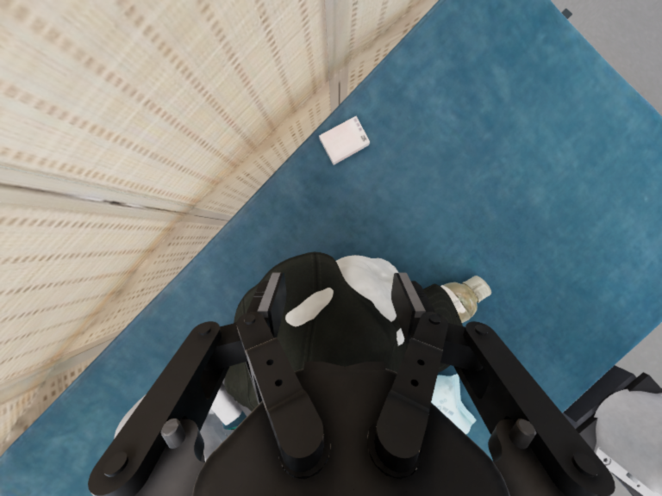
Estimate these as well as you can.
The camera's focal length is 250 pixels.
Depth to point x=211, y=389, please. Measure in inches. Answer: 4.2in
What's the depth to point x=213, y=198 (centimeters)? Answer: 72.4cm
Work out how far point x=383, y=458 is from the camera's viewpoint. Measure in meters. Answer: 0.066m
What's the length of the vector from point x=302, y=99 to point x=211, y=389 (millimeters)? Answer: 621mm
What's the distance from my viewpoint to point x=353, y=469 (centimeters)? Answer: 6.7cm
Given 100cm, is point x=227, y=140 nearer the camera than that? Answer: Yes
